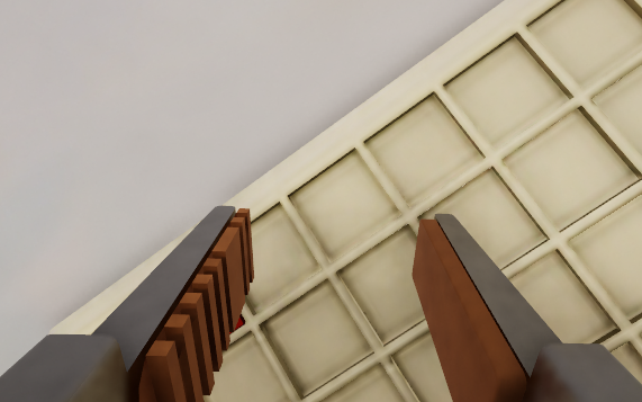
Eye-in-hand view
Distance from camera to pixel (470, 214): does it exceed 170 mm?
No
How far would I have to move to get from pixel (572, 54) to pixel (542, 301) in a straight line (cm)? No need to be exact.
About 7 cm
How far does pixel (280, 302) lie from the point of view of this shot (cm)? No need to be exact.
About 11 cm
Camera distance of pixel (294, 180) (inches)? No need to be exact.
About 4 in
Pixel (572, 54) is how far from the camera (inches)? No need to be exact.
About 4 in
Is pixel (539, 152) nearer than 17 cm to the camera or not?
Yes
